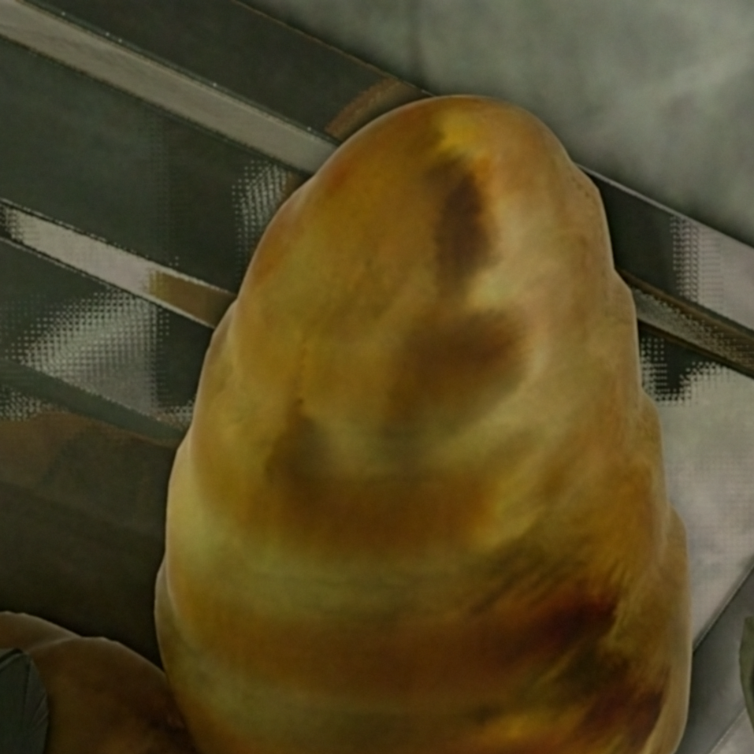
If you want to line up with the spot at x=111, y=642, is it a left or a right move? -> left
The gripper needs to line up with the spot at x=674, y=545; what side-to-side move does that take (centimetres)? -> right by 3.7
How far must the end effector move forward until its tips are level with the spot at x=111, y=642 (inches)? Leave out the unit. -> 0.7
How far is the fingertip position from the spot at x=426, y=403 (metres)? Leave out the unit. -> 0.028
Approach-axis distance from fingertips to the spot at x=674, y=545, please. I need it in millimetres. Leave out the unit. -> 14
